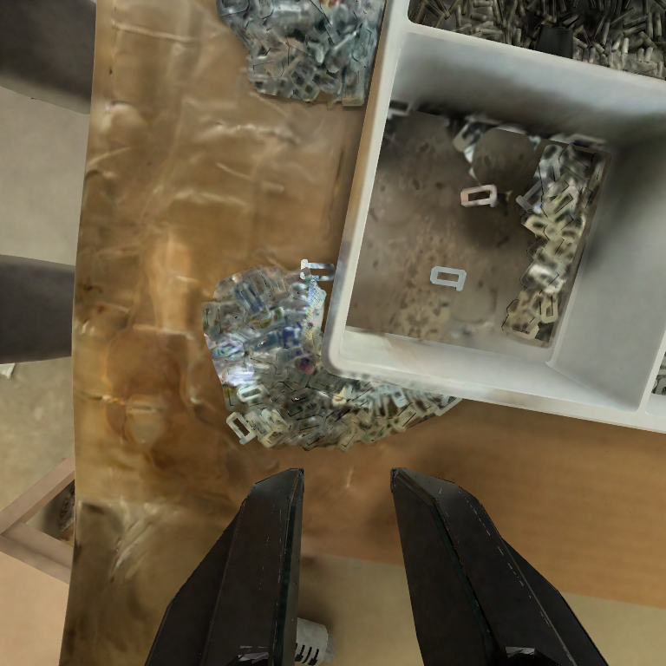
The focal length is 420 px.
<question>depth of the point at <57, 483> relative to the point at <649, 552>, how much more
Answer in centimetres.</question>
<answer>by 55.0 centimeters</answer>
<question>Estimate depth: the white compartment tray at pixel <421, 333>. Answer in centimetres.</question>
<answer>That's 14.6 centimeters.</answer>
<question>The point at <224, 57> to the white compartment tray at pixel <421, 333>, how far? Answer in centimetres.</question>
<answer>It comes to 10.7 centimeters.</answer>
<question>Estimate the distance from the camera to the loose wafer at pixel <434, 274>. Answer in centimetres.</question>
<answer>Roughly 14.0 centimeters.</answer>
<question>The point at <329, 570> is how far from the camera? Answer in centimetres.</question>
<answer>About 16.6 centimeters from the camera.</answer>
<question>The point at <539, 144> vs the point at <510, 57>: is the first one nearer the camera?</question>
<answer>no</answer>
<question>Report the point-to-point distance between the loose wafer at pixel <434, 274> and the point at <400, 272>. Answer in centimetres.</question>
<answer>Best guess: 1.1 centimeters.</answer>
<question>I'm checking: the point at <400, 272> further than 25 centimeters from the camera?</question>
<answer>no</answer>
